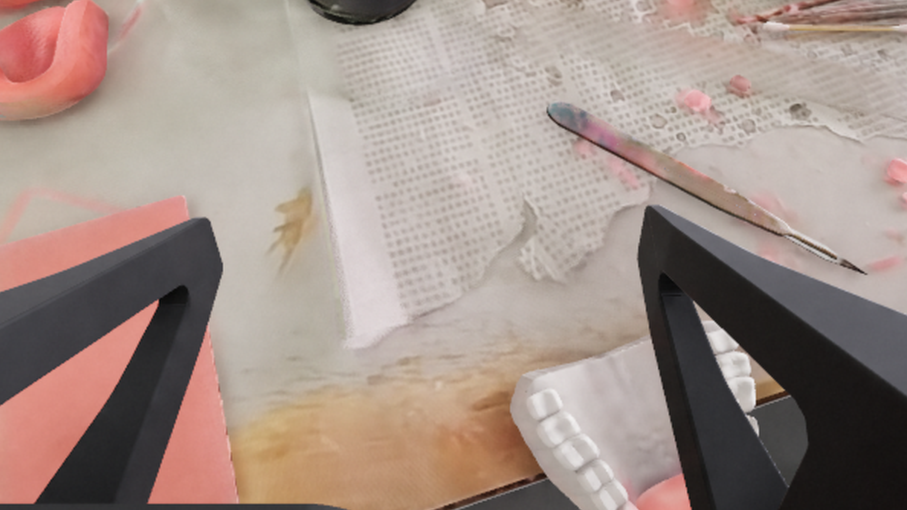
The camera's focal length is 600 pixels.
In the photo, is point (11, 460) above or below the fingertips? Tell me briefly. Point (11, 460) appears below the fingertips in the photo.
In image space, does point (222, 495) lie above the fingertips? No.
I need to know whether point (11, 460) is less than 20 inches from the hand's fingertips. yes
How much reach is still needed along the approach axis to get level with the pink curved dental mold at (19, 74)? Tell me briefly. About 5.6 inches along the axis.
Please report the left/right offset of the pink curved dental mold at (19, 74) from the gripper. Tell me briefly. About 7.4 inches left.
